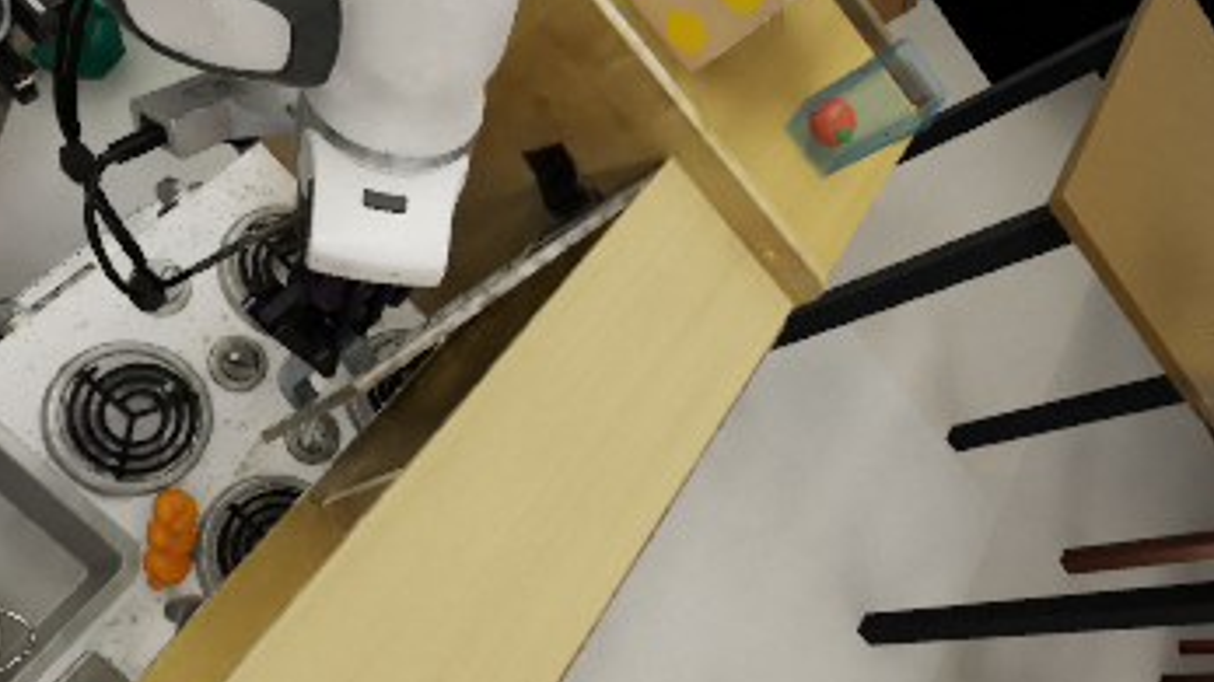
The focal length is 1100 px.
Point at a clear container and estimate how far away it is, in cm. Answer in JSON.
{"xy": [827, 134], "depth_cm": 87.1}
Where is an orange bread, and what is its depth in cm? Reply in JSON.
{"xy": [173, 561], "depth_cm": 91.1}
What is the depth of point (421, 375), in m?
0.848
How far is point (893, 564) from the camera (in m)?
2.337
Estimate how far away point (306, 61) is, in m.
0.466
